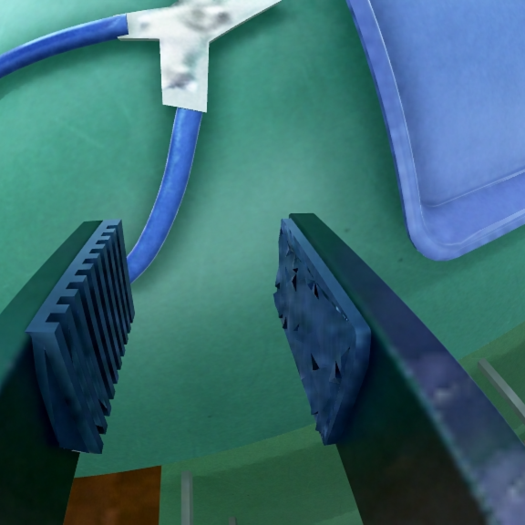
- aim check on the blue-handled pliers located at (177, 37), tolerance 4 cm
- no
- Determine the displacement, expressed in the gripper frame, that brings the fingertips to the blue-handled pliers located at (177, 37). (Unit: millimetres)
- left 7 mm; up 60 mm; forward 55 mm
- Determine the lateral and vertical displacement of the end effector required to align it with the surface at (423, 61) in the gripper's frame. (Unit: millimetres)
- right 92 mm; up 61 mm
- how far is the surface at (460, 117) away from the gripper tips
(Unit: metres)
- 0.14 m
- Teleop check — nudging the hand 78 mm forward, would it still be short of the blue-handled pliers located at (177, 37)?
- no
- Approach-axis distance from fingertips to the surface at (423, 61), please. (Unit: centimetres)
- 6 cm
